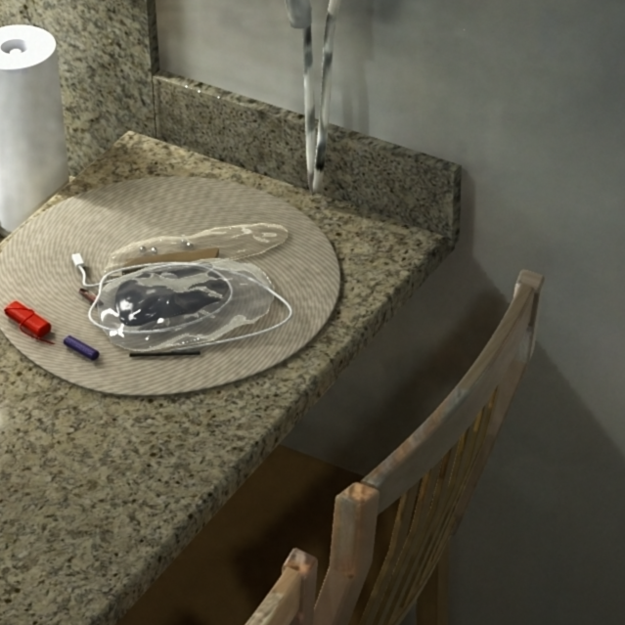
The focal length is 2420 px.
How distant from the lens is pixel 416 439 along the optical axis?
267.1 cm

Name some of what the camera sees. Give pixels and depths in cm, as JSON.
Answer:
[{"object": "clear plastic bag", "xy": [186, 311], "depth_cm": 296.3}, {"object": "paper towel roll", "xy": [23, 158], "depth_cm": 323.6}, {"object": "white cable", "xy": [78, 262], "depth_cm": 306.6}, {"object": "chair", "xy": [294, 608], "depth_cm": 252.9}]

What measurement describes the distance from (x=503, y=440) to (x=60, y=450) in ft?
2.445

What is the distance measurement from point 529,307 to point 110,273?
0.541 meters

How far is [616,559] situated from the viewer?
332.1 cm

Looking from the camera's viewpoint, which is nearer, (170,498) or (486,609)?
(170,498)

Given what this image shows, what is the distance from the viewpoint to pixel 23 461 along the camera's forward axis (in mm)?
2798

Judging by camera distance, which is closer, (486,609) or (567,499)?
(567,499)

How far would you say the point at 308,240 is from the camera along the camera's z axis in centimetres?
311.9

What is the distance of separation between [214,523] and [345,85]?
0.604m

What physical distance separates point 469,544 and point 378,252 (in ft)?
1.844

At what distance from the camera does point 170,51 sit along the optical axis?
323.7 centimetres

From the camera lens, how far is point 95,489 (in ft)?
9.047

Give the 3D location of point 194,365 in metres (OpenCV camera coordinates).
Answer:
(-0.143, 0.064, 2.923)

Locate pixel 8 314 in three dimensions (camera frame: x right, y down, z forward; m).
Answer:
(-0.376, 0.002, 2.991)

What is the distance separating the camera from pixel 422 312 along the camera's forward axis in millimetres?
3257

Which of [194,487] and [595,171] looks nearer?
[194,487]

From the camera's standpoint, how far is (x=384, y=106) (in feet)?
10.131
